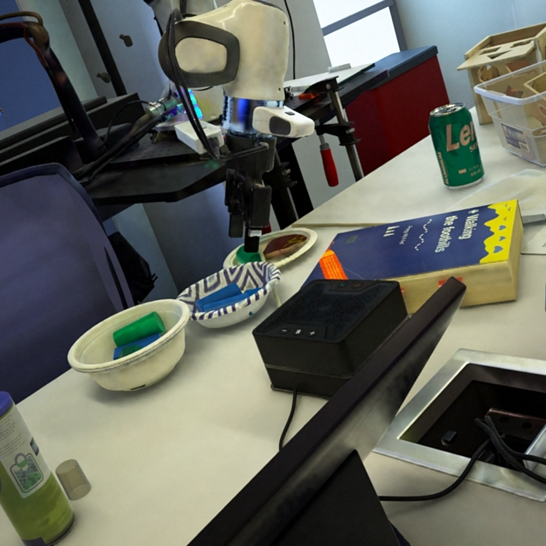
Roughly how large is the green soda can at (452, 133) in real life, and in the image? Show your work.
Real size ≈ 13.1 cm
Edges: (445, 105), (467, 187)
Size in the image = √((467 - 445)² + (187 - 105)²) = 85 px
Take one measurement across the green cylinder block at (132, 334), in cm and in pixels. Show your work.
Real size ≈ 6.5 cm
Edges: (115, 343), (162, 320)
Size in the image = √((162 - 115)² + (343 - 320)²) = 52 px
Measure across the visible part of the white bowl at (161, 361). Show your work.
Real size ≈ 12.8 cm
Edges: (86, 373), (187, 322)
Size in the image = √((187 - 86)² + (373 - 322)²) = 113 px
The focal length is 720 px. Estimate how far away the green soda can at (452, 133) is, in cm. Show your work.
Distance = focal length · real size / size in the image = 720 · 13.1 / 85 = 111.0 cm
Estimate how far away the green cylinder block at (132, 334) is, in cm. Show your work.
Distance = focal length · real size / size in the image = 720 · 6.5 / 52 = 90.0 cm
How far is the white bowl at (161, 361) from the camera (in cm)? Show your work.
Distance = focal length · real size / size in the image = 720 · 12.8 / 113 = 81.6 cm
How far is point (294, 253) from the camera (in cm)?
105.4
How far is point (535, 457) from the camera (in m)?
0.510
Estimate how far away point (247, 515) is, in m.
0.302
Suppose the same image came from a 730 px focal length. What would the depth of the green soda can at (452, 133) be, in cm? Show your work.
Distance = focal length · real size / size in the image = 730 · 13.1 / 85 = 112.5 cm
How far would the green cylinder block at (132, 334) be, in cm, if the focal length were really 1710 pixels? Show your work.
Distance = focal length · real size / size in the image = 1710 · 6.5 / 52 = 213.8 cm
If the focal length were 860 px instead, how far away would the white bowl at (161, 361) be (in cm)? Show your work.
Distance = focal length · real size / size in the image = 860 · 12.8 / 113 = 97.4 cm
